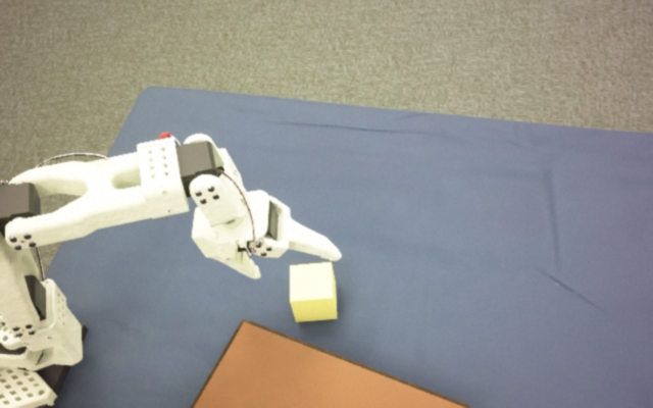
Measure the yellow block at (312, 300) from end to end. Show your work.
True span ~ 5.4 cm
Edges: (310, 264), (314, 320)
Apparent span = sqrt((314 - 310)**2 + (320 - 264)**2) = 56 px
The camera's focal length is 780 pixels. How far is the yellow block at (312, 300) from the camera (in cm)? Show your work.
Distance = focal length * true span / apparent span = 780 * 5.4 / 56 = 75.2 cm
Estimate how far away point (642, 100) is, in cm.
184.7
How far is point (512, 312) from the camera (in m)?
0.739
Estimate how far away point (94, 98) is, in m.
2.067
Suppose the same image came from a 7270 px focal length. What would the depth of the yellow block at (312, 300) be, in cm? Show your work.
Distance = focal length * true span / apparent span = 7270 * 5.4 / 56 = 701.0 cm
